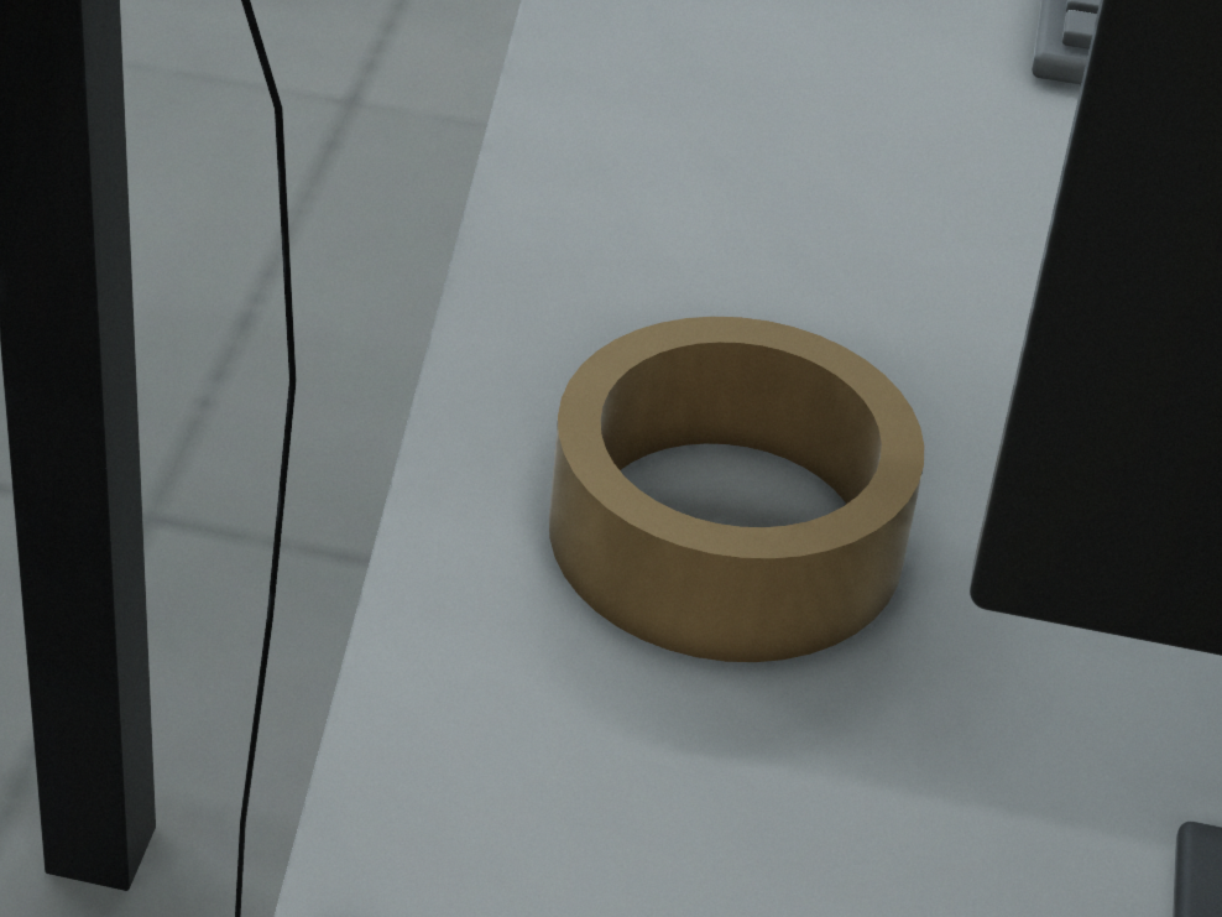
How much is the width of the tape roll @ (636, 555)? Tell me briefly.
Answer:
Close to 91 mm.
